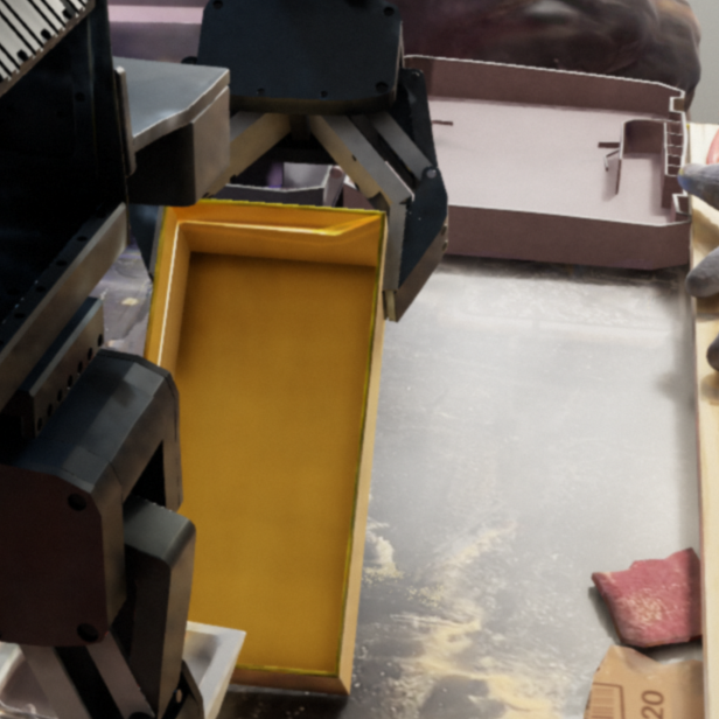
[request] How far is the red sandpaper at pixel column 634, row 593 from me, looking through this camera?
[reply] 70.2cm.
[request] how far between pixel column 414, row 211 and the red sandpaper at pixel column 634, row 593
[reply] 17.9cm.
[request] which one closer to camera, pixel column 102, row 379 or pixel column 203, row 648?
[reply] Pixel column 102, row 379.
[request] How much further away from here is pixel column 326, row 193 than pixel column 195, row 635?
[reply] 49.4cm.
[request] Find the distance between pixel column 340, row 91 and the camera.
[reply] 67.7cm.
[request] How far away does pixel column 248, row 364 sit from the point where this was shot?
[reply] 69.0cm.
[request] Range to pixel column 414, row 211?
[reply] 67.2cm.
